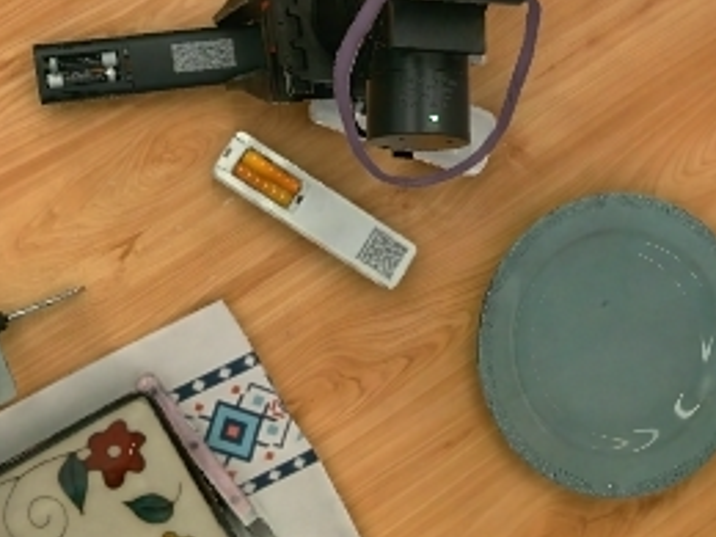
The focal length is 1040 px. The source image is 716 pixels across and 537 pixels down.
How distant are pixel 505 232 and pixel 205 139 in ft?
0.75

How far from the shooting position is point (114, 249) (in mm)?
704

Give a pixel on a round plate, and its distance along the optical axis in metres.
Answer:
[604,296], 0.769 metres

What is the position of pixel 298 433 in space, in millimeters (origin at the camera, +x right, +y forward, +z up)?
(-40, 719, -113)

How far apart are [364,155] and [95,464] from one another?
12.42 inches

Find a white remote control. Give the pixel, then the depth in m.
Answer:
[318,218], 0.709 m

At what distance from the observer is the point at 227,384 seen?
2.339 feet

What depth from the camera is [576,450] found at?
0.76 m

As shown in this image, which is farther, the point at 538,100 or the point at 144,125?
the point at 538,100

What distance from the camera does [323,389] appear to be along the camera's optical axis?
73.4 cm

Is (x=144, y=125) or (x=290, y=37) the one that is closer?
(x=290, y=37)

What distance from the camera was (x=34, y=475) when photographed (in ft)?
2.22

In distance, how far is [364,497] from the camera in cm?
74.1

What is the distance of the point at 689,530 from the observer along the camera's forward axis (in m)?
0.79

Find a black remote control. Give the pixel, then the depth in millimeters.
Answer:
(235, 45), 701 millimeters

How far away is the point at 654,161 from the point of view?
78.3 centimetres

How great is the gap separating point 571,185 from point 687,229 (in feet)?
0.30

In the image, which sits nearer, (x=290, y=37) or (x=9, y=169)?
(x=290, y=37)

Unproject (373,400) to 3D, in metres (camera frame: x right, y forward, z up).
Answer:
(0.011, 0.741, -0.093)

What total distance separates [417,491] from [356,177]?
0.748 feet
